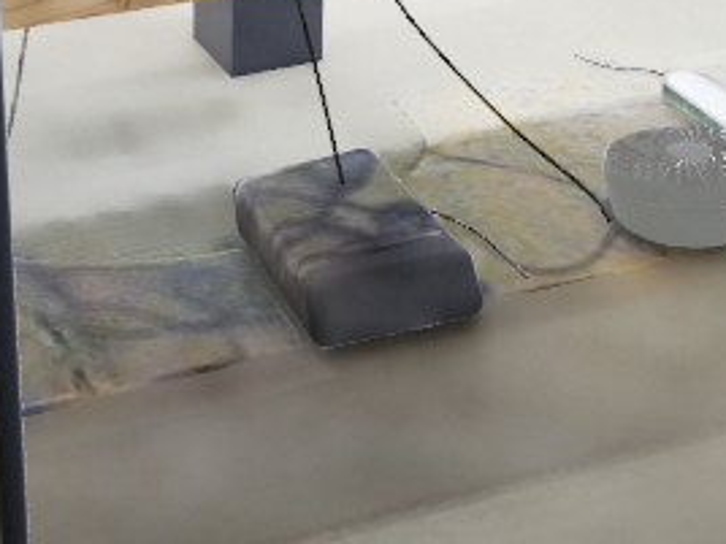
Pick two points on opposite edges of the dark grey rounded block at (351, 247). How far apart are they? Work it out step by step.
True size: about 21.5 cm
Endpoints: (263, 269), (444, 224)
Size in the image = sqrt((444 - 263)^2 + (269 - 224)^2) = 187 px
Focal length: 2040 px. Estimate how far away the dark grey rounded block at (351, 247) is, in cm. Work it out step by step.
Distance from the camera = focal length * true size / size in the image = 2040 * 21.5 / 187 = 234.5 cm
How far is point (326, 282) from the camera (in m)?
2.253
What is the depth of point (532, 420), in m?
2.159
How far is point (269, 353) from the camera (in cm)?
226.9
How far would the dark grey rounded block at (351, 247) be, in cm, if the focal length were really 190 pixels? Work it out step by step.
Distance from the camera = focal length * true size / size in the image = 190 * 21.5 / 187 = 21.8 cm
